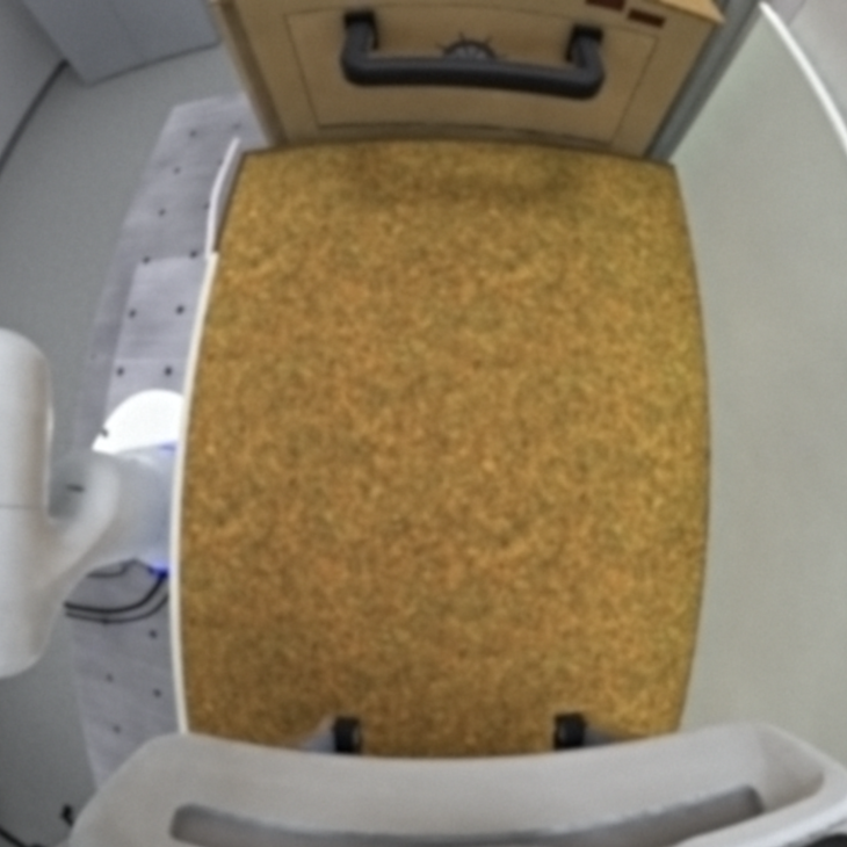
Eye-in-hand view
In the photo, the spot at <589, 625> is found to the right of the gripper.
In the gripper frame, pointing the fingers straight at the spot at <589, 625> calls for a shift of 12.1 cm to the right and 1.1 cm down.
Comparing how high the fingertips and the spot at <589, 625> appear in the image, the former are lower.
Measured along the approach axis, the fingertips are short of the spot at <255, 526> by 19.4 cm.
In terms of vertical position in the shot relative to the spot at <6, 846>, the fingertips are further up.
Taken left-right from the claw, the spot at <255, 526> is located 16.0 cm to the left.
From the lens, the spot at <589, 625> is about 35.0 cm away.
